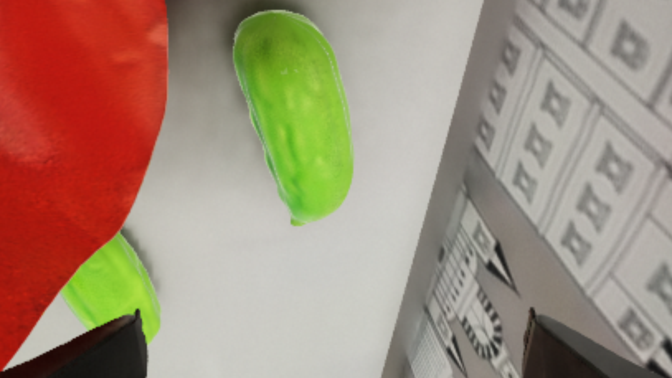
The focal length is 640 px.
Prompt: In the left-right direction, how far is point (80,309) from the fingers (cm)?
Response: About 13.8 cm to the left.

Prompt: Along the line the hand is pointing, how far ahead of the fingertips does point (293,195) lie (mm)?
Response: 181 mm ahead.

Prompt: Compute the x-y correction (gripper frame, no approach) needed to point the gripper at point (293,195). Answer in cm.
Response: Move 2.2 cm to the left and 4.6 cm down.

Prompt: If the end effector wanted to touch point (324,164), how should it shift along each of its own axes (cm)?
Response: The TCP reaches point (324,164) after a tool-frame translation of 0.6 cm to the left, 2.4 cm down and 16.9 cm forward.

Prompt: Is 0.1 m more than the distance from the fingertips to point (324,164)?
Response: No.

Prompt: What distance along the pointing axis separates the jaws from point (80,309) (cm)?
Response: Point (80,309) is 16.3 cm ahead.

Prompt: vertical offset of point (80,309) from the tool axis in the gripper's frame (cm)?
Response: The up/down offset of point (80,309) from the tool axis, in the gripper's own frame, is 10.4 cm down.

